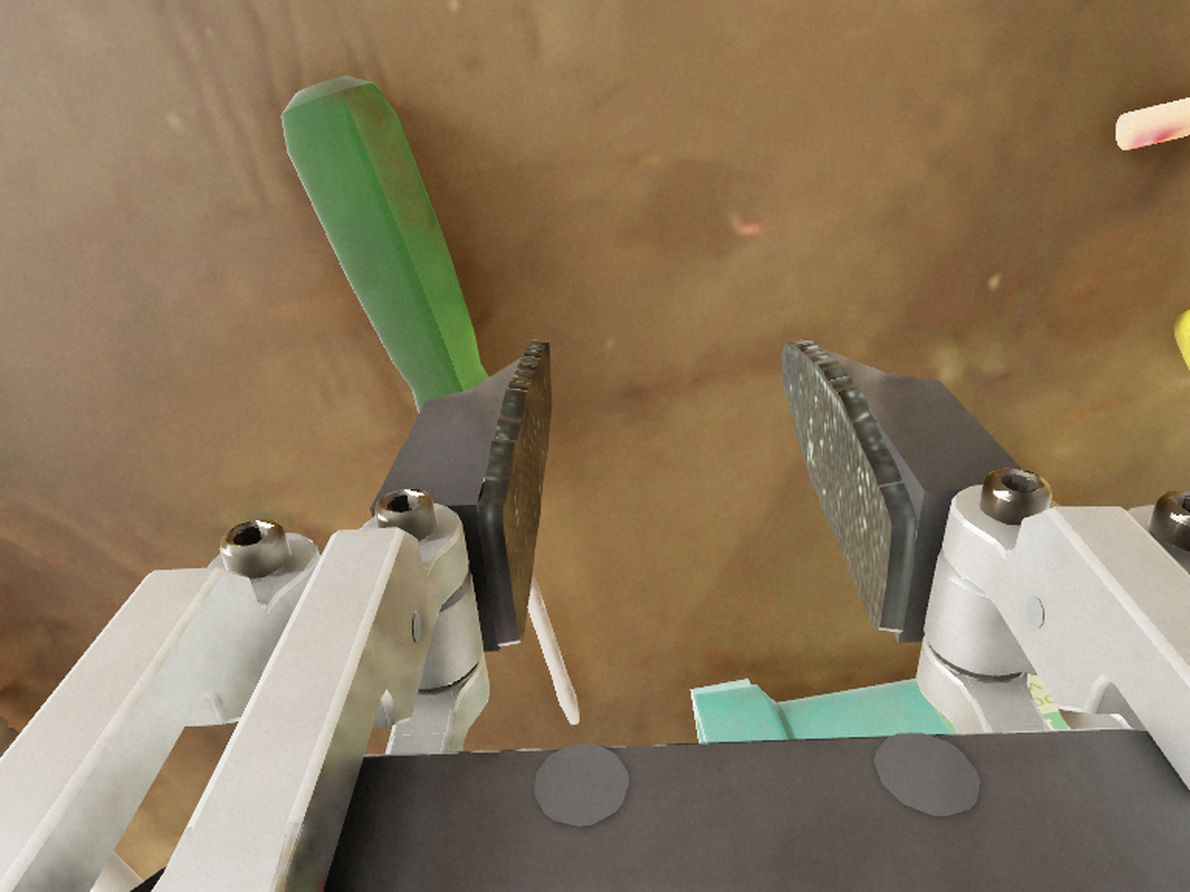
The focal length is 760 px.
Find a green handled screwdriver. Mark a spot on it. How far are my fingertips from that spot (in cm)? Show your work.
Where the fingertips would meet: pixel (665, 361), depth ≈ 13.3 cm
Green handled screwdriver: pixel (366, 206), depth ≈ 15.8 cm
Ahead = object depth - fingertip depth = 15.8 - 13.3 = 2.5 cm
Right of the fingertips ≈ -6.0 cm
Down from the fingertips ≈ -3.5 cm
Total distance = √(ahead² + right² + down²) = √(2.5² + (-6.0)² + (-3.5)²) = 7.4 cm
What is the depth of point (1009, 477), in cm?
6.9
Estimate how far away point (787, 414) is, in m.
0.205
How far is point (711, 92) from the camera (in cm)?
17.1
